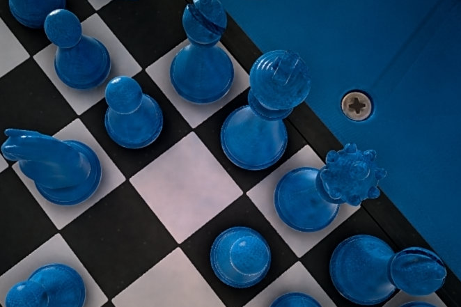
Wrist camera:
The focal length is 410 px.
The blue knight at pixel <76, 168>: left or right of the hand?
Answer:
Left
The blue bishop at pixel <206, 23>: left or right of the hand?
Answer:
Right
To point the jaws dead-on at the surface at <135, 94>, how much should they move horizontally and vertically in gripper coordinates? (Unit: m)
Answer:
Left: 0.005 metres, down: 0.013 metres
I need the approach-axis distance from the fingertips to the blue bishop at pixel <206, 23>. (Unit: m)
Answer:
0.015 metres
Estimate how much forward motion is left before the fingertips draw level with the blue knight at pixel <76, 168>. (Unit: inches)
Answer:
1.1 inches
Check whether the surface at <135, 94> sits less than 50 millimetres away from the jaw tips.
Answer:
Yes
